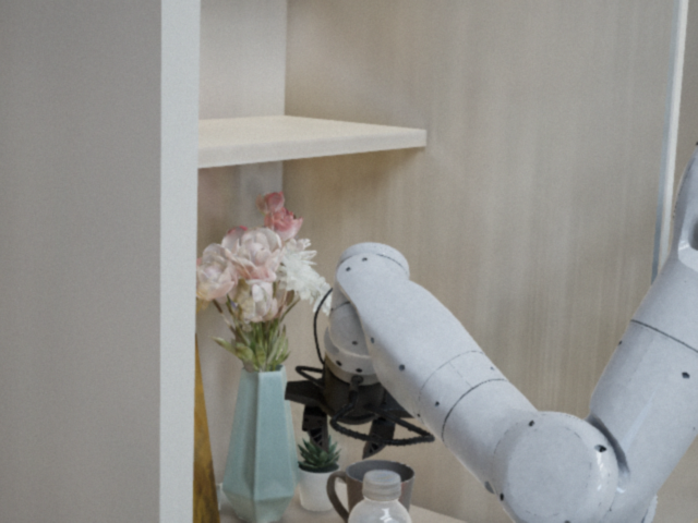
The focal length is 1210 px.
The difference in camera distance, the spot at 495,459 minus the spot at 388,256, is -0.21 meters.
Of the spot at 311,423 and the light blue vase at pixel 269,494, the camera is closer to the spot at 311,423.
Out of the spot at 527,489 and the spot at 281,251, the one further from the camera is the spot at 281,251.
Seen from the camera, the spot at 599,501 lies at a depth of 0.94 meters.
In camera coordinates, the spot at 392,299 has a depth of 1.15 meters.
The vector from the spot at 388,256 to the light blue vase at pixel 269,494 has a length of 0.49 meters.
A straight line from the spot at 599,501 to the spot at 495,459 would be 0.10 meters long.
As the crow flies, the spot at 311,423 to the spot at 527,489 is 0.43 meters.
